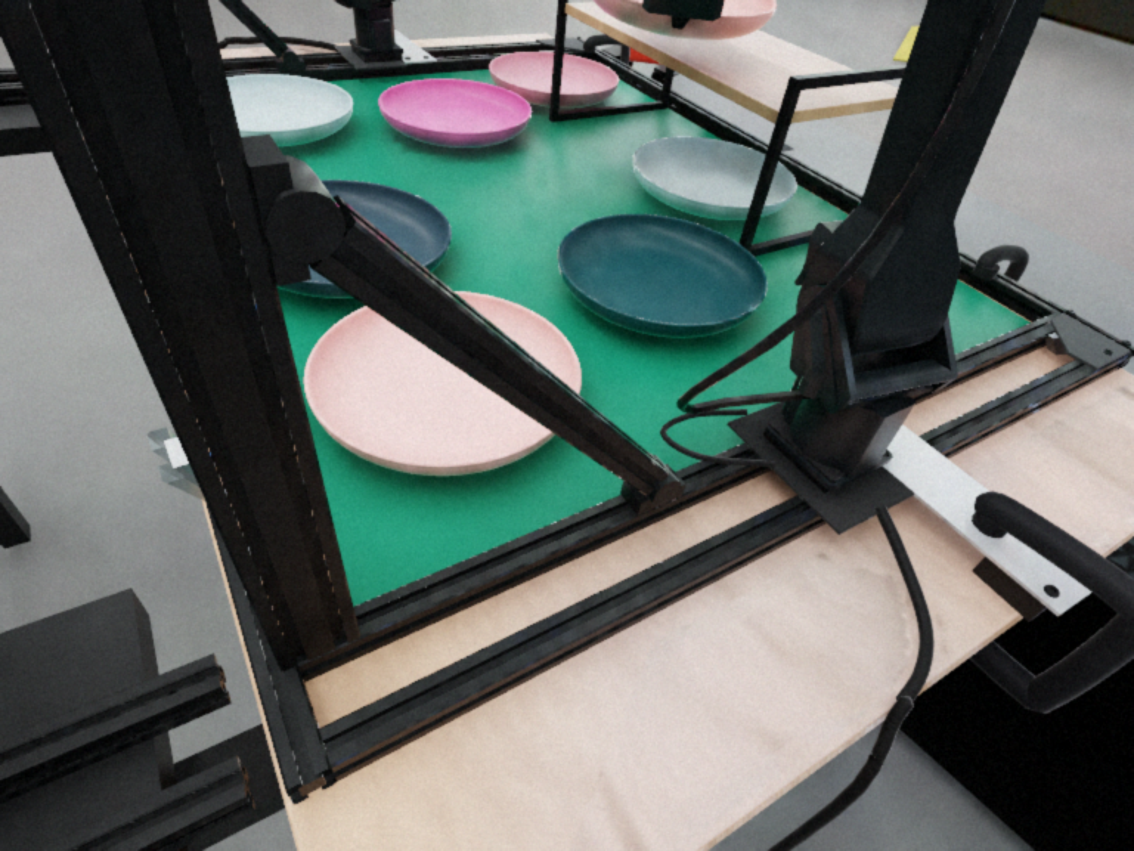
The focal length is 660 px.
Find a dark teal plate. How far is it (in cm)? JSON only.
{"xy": [663, 272], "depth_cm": 65.9}
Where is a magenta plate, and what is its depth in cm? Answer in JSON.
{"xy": [443, 105], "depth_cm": 92.4}
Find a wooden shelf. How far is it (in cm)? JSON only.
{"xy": [737, 76], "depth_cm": 67.8}
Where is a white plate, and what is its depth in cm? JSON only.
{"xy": [688, 180], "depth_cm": 82.5}
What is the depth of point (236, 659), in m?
1.104
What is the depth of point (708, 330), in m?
0.558
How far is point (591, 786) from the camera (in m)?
0.321
